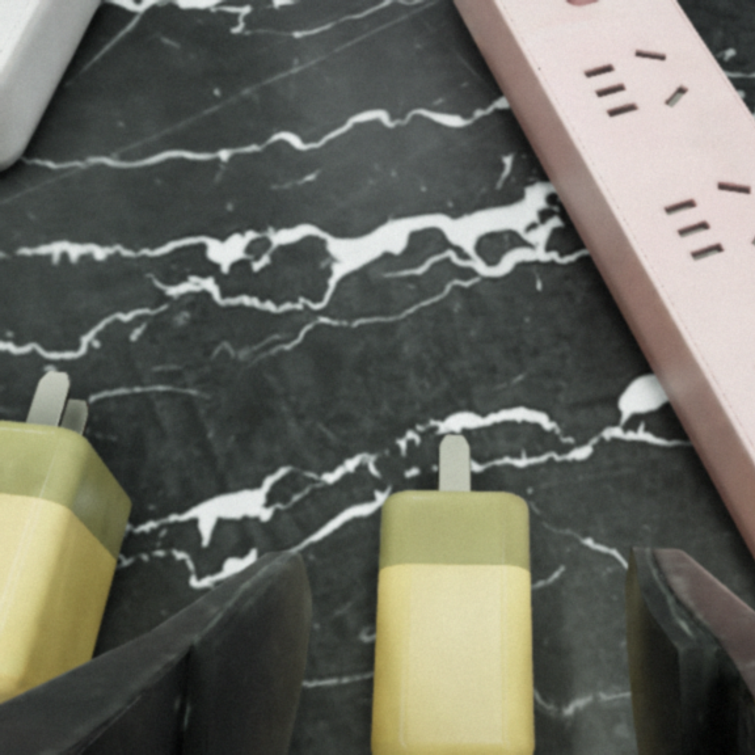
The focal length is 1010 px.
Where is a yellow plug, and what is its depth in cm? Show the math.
Position in the image: (450, 707)
Endpoints: (377, 594), (530, 594)
Apparent span = 530 − 377 = 153 px
Real span ≈ 2.6 cm
Distance = focal length × real span / apparent span = 1010 × 2.6 / 153 = 17.2 cm
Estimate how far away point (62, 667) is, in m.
0.180
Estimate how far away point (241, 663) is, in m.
0.114
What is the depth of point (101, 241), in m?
0.242
